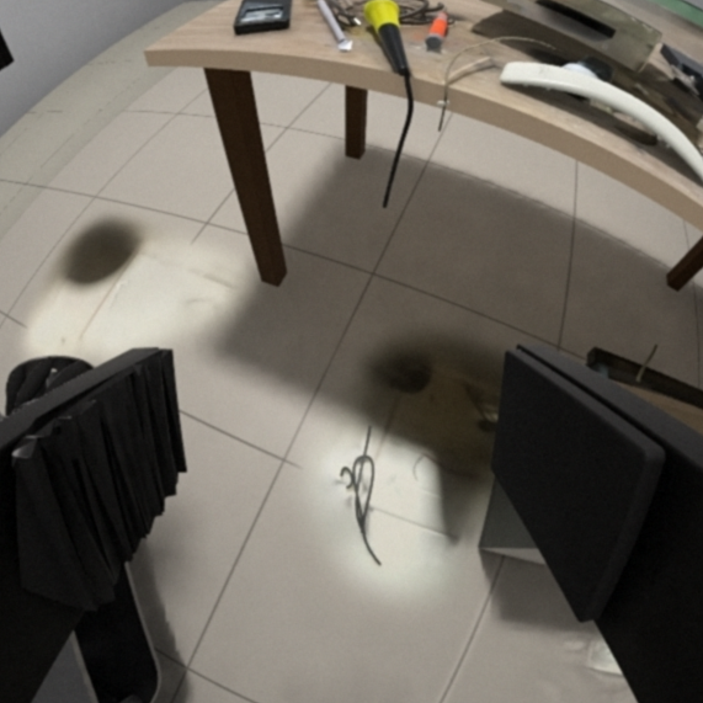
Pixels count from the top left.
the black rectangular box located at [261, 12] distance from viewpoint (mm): 337
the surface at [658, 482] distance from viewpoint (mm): 36
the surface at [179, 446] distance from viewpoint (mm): 80
